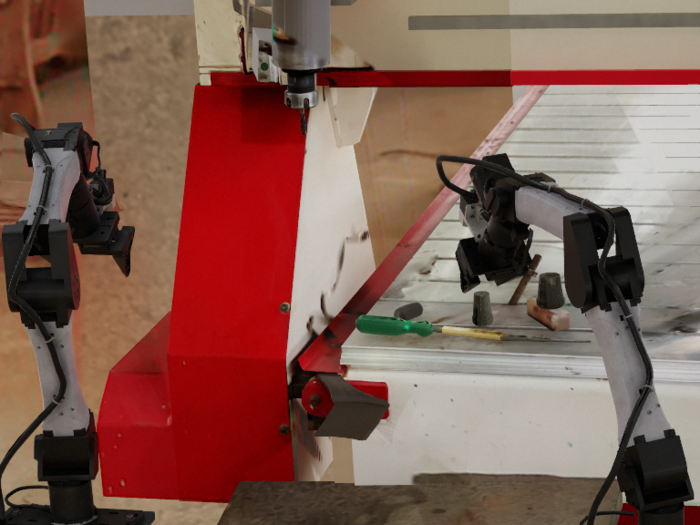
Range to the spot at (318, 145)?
3.57 m
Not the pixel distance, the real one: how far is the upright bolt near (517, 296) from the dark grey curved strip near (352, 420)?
0.42 m
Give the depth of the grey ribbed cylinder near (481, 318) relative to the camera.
3.44 m
